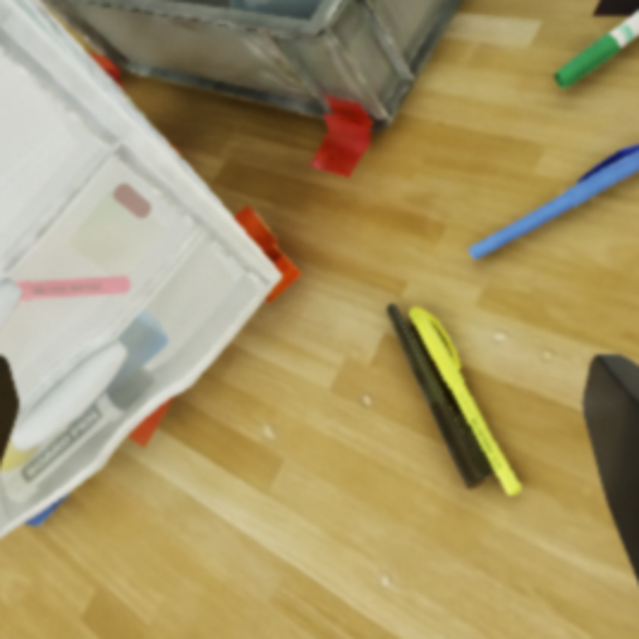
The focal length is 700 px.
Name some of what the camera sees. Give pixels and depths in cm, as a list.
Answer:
- black pen (465, 460): 41.3 cm
- small red bracket (338, 161): 56.5 cm

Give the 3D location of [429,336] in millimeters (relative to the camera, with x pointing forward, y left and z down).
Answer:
(457, -73, 9)

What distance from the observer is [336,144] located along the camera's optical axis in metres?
0.574

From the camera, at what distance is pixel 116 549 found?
0.510 metres

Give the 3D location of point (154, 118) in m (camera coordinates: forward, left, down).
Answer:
(0.695, 0.162, -0.202)

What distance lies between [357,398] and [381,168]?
187 mm

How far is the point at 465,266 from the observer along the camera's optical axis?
0.479 meters

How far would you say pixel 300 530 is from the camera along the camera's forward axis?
456 mm

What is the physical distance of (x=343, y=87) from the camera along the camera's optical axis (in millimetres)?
535

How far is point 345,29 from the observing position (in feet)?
1.614

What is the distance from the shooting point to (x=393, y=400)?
1.519 ft

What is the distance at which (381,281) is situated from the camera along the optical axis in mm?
504
